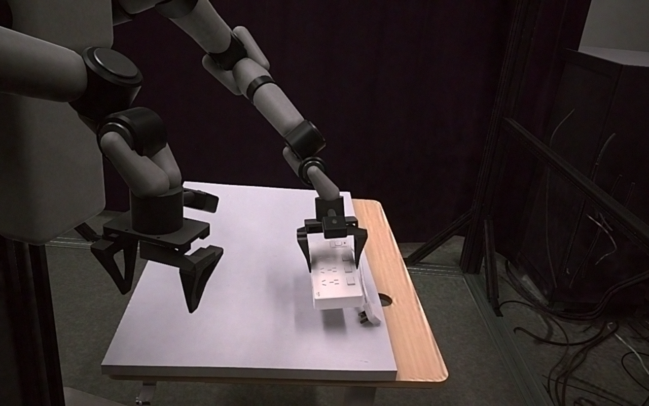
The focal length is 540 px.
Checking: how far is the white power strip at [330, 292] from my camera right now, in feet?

3 ft

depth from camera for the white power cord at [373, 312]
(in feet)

3 ft

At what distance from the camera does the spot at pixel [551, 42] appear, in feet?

7 ft

